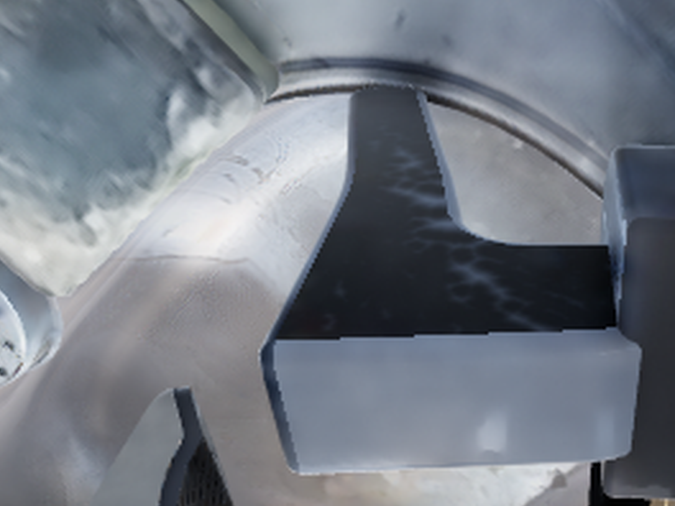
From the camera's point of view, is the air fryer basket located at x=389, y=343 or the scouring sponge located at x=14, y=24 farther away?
scouring sponge

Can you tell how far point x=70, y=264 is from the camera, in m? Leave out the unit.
0.277

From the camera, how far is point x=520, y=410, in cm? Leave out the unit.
11.4

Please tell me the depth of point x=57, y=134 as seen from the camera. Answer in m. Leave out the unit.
0.255

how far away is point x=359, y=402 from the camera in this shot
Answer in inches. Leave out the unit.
4.6

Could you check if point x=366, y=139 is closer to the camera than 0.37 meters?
yes

